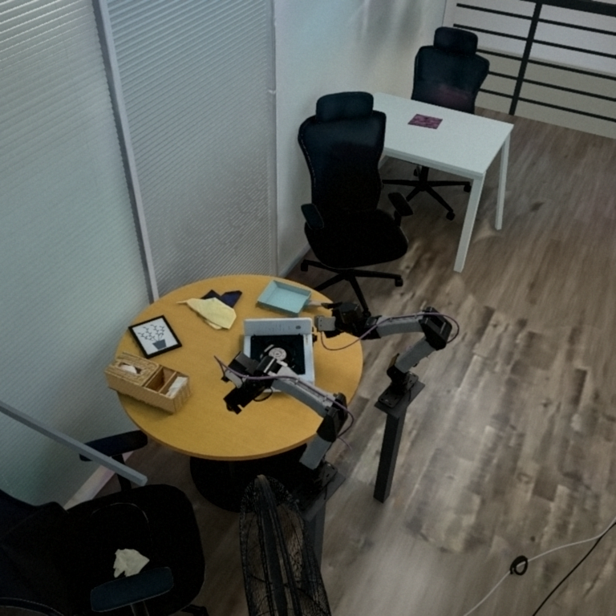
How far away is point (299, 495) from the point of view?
2159mm

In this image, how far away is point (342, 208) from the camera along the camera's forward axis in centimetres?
384.3

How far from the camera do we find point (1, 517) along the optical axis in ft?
7.205

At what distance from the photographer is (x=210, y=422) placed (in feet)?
7.918

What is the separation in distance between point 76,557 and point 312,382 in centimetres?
105.0

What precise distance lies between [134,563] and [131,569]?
0.022 m

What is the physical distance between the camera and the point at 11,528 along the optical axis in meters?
2.209

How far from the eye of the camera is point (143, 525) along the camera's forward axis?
2395 millimetres

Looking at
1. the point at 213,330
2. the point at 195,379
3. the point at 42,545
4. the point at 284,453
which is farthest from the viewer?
the point at 284,453

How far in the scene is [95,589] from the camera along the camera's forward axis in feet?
6.542

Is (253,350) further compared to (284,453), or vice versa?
(284,453)

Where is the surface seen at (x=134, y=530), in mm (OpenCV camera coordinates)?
(-628, 806, 2359)

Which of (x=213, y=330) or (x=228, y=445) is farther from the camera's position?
(x=213, y=330)

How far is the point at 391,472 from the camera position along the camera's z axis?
9.352ft

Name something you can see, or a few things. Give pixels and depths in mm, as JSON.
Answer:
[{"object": "wicker tissue box", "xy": [133, 389], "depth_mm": 2452}, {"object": "light blue square pan", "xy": [277, 290], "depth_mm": 2962}, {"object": "white portable stove", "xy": [249, 326], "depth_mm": 2595}, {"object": "yellow cloth", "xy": [215, 314], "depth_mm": 2814}]

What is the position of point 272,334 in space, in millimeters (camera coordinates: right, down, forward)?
(-144, 105, 2638)

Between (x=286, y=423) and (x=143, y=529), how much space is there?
648 millimetres

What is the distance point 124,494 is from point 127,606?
451 mm
